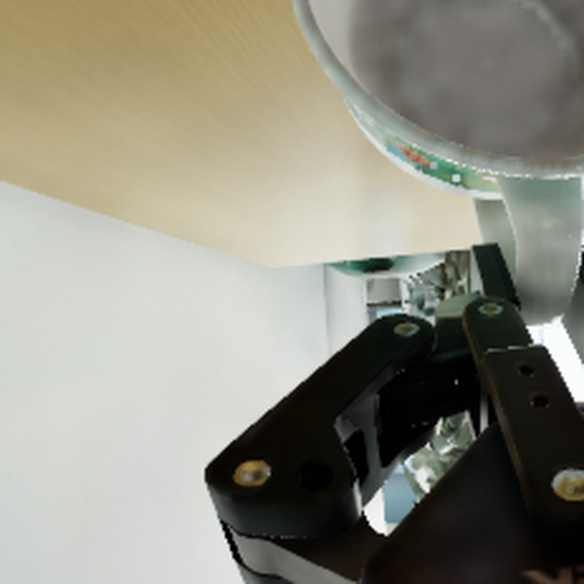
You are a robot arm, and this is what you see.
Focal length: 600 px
the white green cup at pixel 542,8 depth:
19.5cm
d(the white green cup at pixel 542,8, the spot at pixel 337,496):
19.8cm
spatial distance the spot at pixel 345,165 to the spot at pixel 61,39:
35.7cm
camera-to-spot at pixel 504,3 distance:
19.9cm
nearest pick (the spot at pixel 337,496, the spot at pixel 132,284):
The spot at pixel 337,496
depth reading for the spot at pixel 484,92:
20.1cm
range the spot at pixel 132,284 to the spot at pixel 504,3:
72.4cm
